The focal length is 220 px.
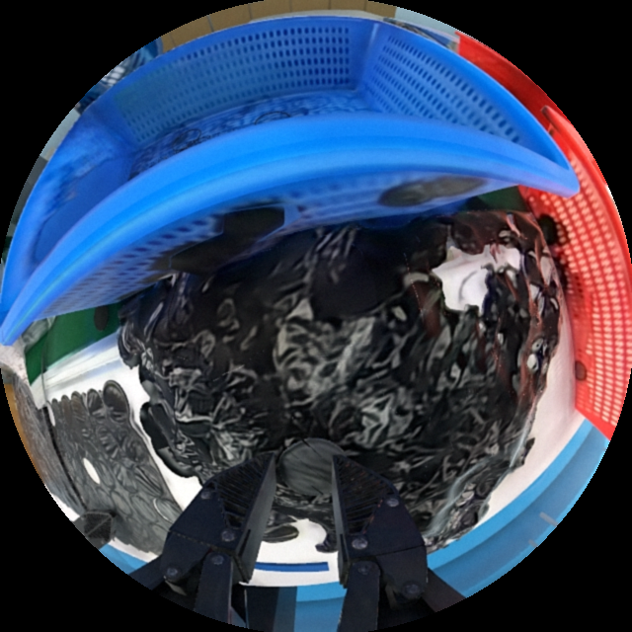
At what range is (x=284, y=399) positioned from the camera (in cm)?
12.3

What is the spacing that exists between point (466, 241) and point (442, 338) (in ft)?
0.277

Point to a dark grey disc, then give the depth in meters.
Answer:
(299,462), 0.100 meters

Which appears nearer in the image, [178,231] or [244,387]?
[178,231]

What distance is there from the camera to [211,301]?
0.129 m

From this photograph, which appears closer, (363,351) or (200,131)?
(363,351)

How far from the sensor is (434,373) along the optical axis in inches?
4.86

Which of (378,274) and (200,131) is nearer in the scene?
(378,274)

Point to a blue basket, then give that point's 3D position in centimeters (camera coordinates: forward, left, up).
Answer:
[80, 243], at (3.1, 6.1, 1.9)

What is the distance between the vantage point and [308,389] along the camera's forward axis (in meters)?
0.122

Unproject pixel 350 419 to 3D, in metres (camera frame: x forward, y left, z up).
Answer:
(0.121, -0.020, -0.062)

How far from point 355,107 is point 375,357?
10.68 inches

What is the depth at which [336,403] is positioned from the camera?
12.4 cm

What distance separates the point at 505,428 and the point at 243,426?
197 millimetres

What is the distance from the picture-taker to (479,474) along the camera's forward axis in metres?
0.119

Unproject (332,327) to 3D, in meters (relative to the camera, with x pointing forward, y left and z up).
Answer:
(0.126, -0.009, -0.007)

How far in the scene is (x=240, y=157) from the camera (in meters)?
0.032

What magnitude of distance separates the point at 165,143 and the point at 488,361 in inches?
15.81

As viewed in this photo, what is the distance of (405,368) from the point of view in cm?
12.4
